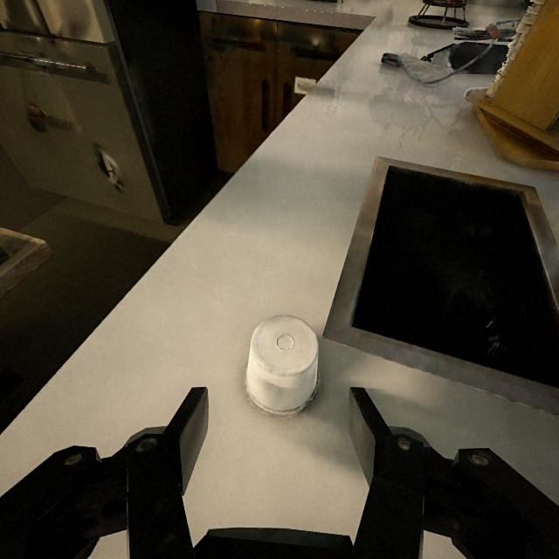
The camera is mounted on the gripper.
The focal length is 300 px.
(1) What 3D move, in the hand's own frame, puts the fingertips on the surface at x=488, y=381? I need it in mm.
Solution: Right 137 mm; down 14 mm; forward 52 mm
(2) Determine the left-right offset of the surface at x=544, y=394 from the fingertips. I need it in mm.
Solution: Right 170 mm
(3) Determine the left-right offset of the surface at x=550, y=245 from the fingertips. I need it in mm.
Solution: Right 260 mm
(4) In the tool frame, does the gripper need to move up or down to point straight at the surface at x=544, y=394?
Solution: Down
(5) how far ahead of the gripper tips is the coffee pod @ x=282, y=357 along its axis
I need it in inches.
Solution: 0.6 in
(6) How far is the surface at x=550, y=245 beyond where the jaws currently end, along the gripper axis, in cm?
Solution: 15.3 cm
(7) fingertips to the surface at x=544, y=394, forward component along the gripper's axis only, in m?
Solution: 0.047 m
